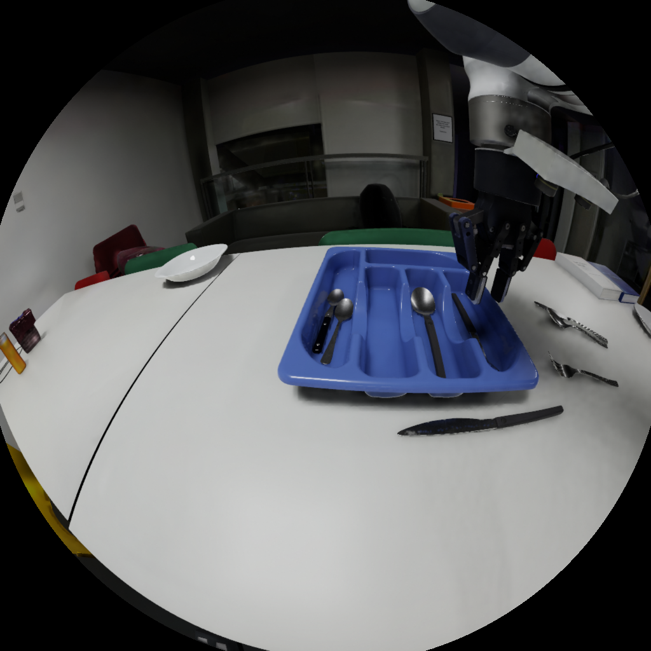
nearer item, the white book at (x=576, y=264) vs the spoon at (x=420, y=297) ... the spoon
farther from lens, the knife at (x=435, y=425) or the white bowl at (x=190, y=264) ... the white bowl
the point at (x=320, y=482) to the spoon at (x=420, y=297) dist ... 30.8 centimetres
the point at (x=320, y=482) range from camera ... 17.3 centimetres
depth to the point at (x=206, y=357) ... 30.8 centimetres
